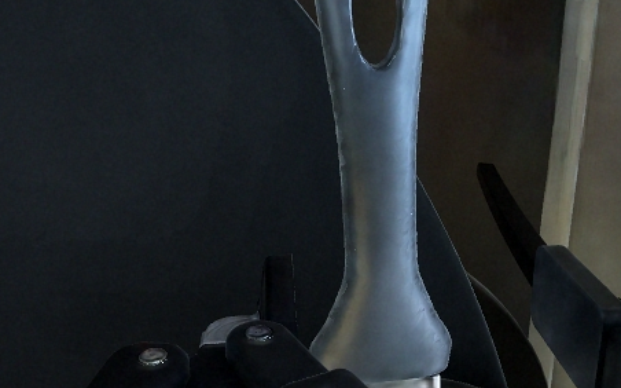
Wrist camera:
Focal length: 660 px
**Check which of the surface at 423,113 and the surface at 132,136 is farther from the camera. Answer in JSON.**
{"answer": "surface at 423,113"}

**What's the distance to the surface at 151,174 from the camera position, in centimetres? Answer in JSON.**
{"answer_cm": 27.5}

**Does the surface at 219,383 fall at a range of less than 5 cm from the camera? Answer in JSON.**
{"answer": false}

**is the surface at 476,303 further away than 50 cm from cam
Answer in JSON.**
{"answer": false}

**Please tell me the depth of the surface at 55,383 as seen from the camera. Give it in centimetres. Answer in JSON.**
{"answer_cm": 30.5}

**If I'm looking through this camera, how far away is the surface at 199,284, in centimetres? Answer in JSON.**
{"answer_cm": 29.1}

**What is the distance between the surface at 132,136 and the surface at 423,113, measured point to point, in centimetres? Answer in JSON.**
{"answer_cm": 82.1}

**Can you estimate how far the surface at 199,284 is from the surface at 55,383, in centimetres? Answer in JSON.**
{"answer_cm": 8.4}

